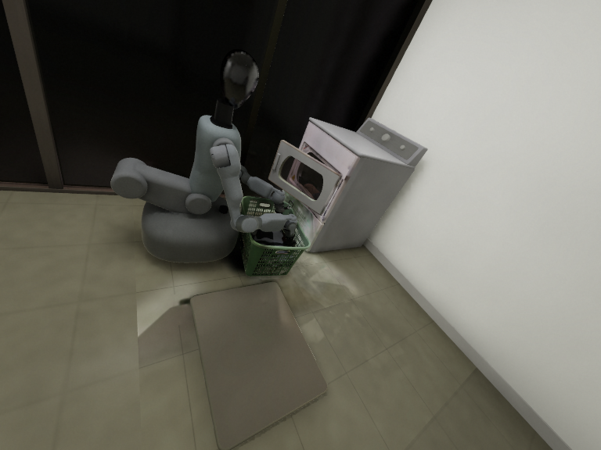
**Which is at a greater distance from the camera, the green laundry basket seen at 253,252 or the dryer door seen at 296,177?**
dryer door

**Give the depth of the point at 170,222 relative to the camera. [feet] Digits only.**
4.2

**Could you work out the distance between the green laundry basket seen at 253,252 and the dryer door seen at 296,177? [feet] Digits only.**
2.4

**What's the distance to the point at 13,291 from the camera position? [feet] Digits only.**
3.3

